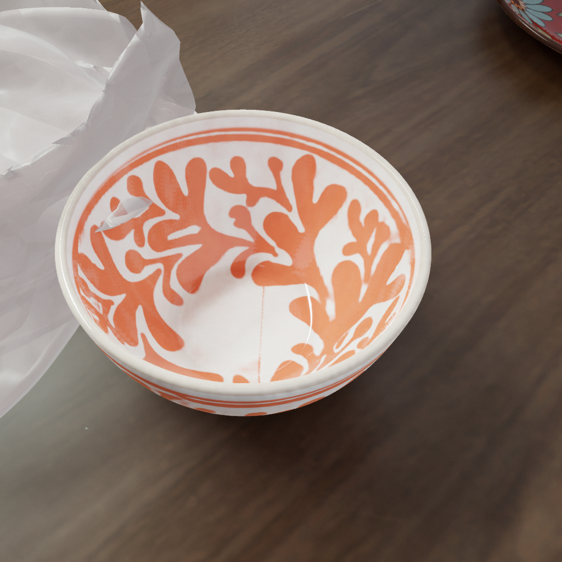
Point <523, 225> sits 300 millimeters from the camera.
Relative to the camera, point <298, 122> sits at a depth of 241 millimeters.
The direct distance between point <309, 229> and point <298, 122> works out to 41 millimeters.
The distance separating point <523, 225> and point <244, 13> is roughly 203 millimeters.
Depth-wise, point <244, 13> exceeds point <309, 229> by 134 millimeters.
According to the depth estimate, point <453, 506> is 222 millimeters from the camera.
